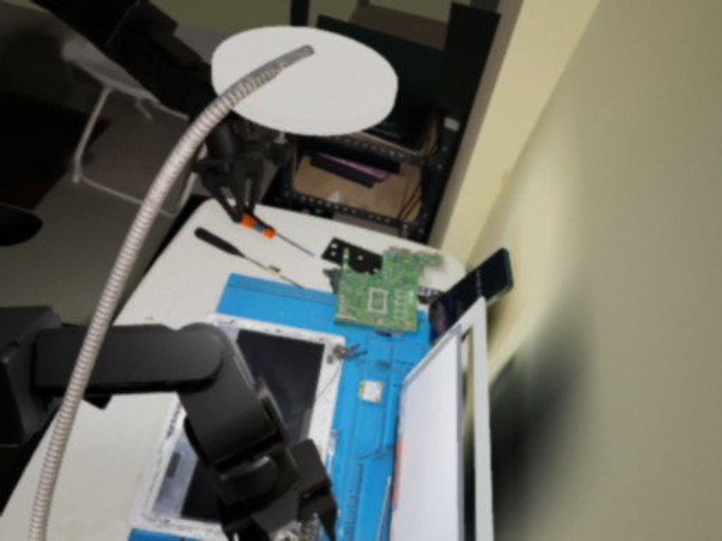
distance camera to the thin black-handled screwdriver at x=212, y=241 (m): 0.981
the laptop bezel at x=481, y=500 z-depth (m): 0.562
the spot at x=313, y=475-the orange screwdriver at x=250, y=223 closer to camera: spot at x=313, y=475
